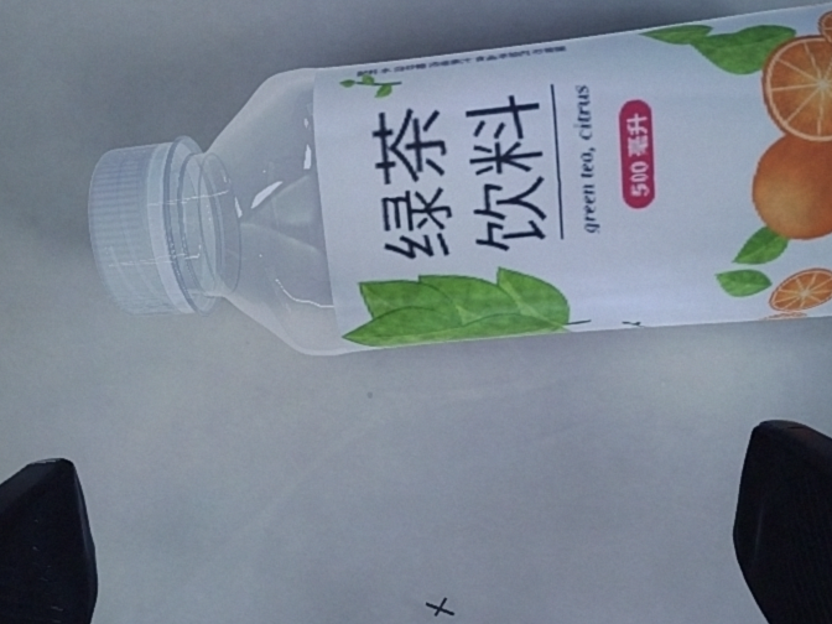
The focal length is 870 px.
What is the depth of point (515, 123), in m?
0.164
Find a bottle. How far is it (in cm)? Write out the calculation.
Location: (596, 166)
Edge pixels: (485, 49), (508, 336)
Size in pixels = √((508 − 485)² + (336 − 49)²) = 288 px
True size ≈ 5.7 cm
Distance = focal length × true size ÷ size in pixels = 870 × 5.7 ÷ 288 = 17.2 cm
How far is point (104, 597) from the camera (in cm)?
25.6
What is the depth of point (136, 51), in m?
0.229
